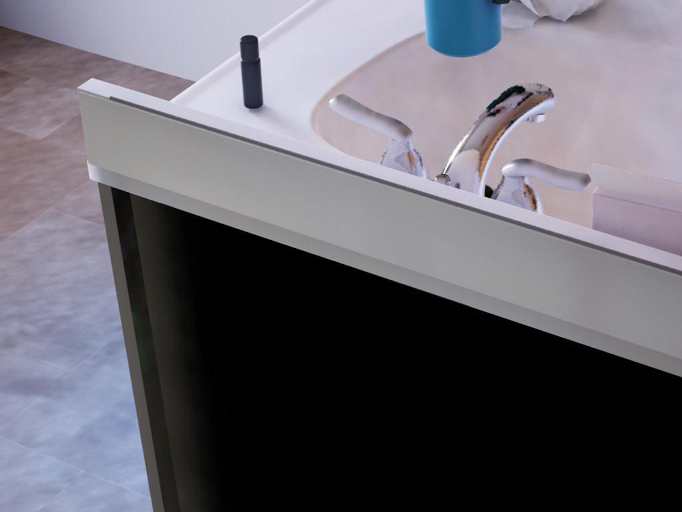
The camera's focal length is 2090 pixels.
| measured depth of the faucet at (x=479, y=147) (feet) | 5 |
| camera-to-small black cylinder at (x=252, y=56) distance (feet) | 6 |
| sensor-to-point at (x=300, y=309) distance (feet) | 6 |
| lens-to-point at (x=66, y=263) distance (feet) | 10 |
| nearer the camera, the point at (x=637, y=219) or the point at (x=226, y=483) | point at (x=637, y=219) |
